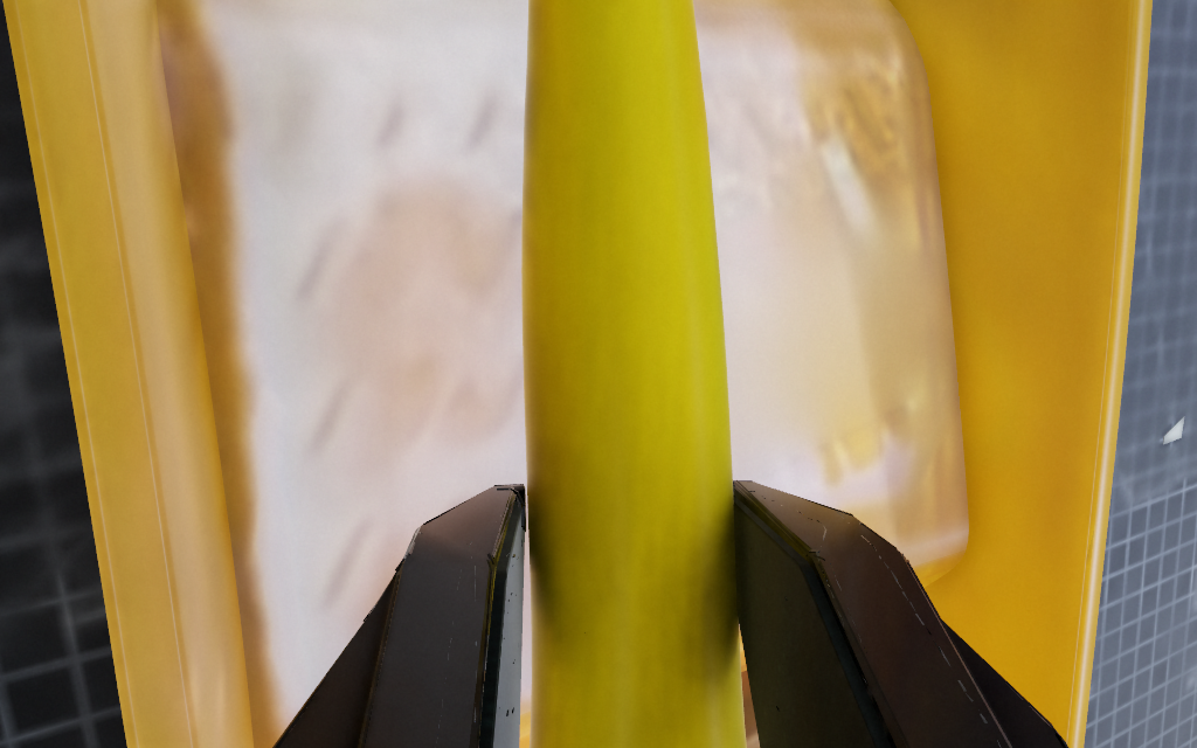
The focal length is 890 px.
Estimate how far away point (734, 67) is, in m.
0.149
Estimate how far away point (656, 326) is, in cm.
8.7
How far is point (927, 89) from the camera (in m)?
0.171
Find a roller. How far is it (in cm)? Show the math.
Location: (648, 181)
Endpoints: (523, 376), (726, 372)
Size in the image = √((726 − 523)² + (376 − 372)²) = 203 px
Real size ≈ 2.1 cm
Distance = focal length × real size ÷ size in the image = 890 × 2.1 ÷ 203 = 9.2 cm
